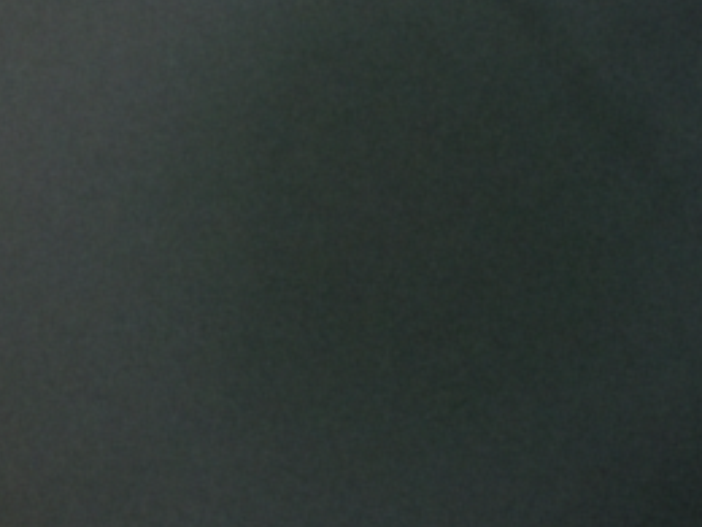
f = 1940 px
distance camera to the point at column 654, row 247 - 24.4 cm
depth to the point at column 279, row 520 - 25.7 cm
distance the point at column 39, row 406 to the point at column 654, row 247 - 8.7 cm
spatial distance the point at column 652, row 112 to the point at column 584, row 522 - 5.3 cm
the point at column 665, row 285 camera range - 24.3 cm
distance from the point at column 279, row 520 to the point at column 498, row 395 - 3.4 cm
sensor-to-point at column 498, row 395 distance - 24.9 cm
